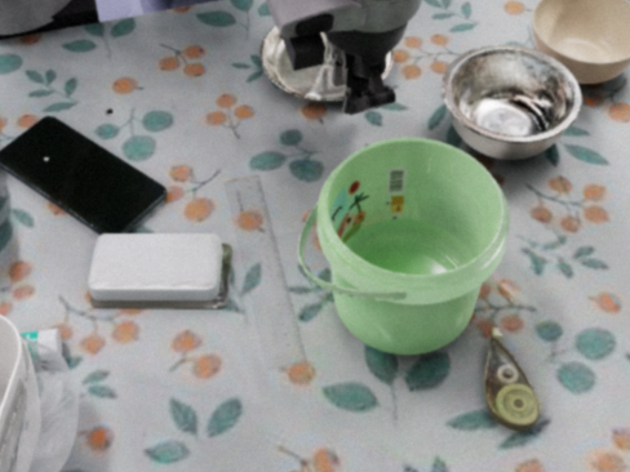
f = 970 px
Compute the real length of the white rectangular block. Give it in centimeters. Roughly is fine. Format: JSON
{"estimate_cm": 12}

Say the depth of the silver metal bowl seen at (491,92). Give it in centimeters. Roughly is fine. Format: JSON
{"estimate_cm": 97}

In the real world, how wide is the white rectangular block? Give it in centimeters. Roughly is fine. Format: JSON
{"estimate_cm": 7}

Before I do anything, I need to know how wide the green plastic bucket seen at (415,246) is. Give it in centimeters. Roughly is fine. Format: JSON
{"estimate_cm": 14}

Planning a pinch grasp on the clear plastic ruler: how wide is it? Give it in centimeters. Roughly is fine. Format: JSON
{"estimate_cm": 3}

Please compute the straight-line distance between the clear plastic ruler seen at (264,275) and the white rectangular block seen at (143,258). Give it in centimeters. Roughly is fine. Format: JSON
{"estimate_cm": 10}

